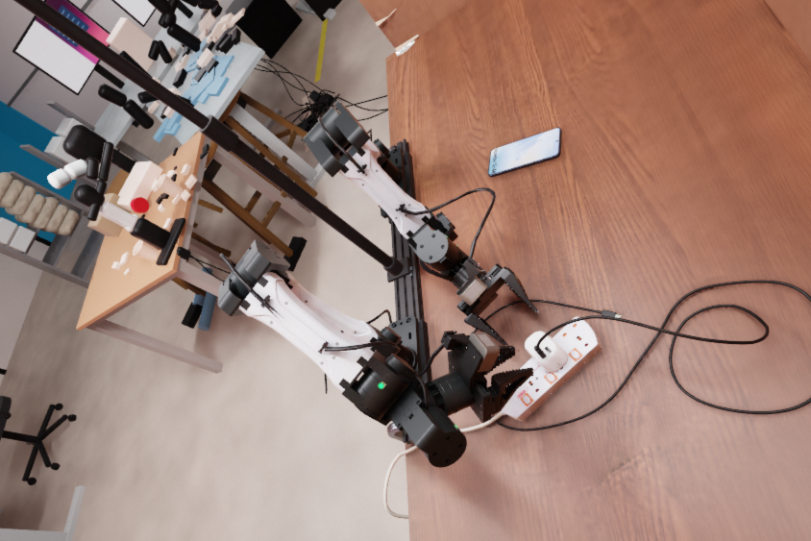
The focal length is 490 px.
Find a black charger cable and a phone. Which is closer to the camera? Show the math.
Black charger cable: at (766, 328), depth ≈ 63.7 cm
Phone: at (544, 152), depth ≈ 100.5 cm
Comparison: 63.7 < 100.5
Closer to the camera: black charger cable
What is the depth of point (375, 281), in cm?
234.2
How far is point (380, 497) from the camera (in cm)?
186.8
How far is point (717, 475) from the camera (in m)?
0.643
